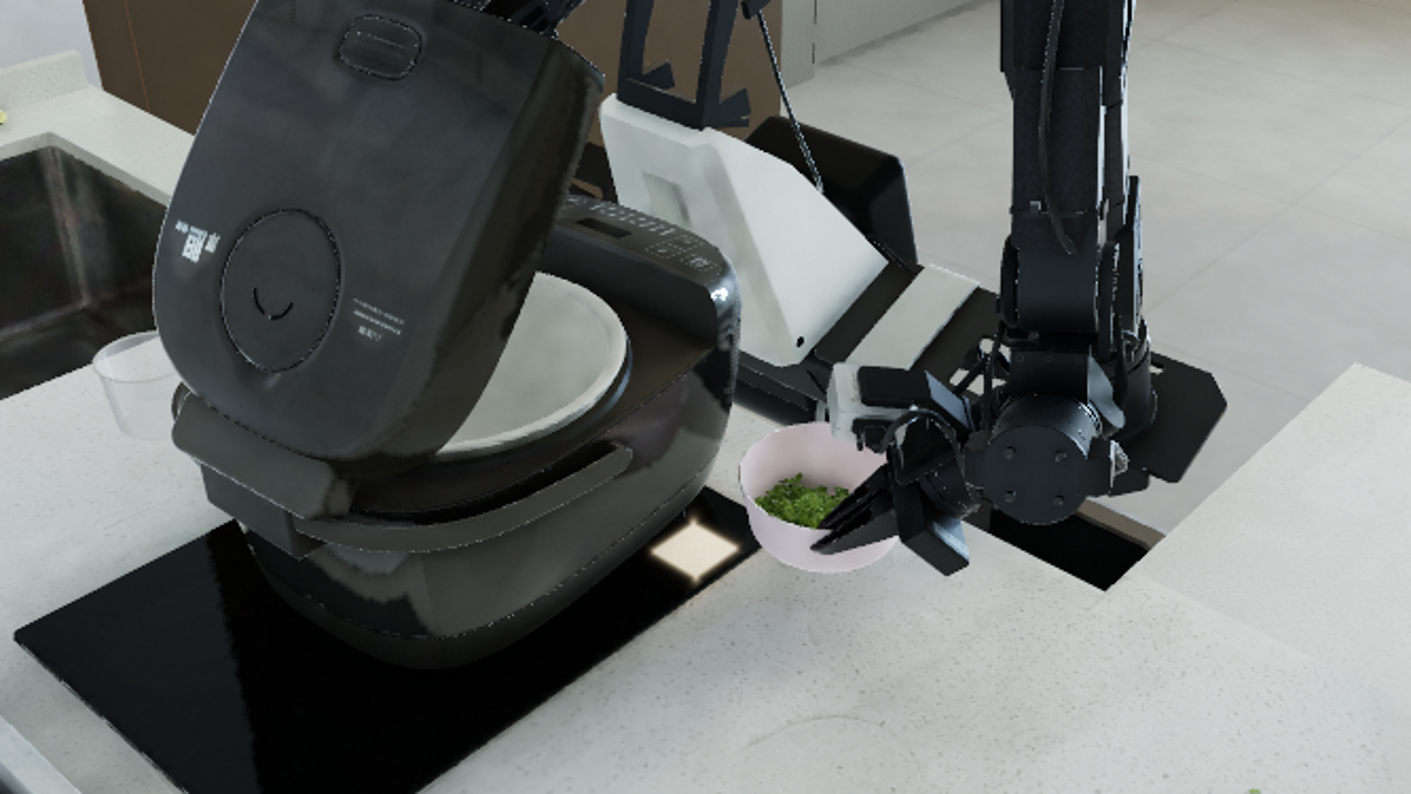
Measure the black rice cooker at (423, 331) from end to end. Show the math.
Physical span: about 37.9 cm
Endpoints: (160, 233), (721, 443)
Apparent span = sqrt((721 - 160)^2 + (443 - 233)^2) = 599 px
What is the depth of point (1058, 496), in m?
0.800
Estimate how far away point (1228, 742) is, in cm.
95.1
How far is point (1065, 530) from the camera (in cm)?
215.4
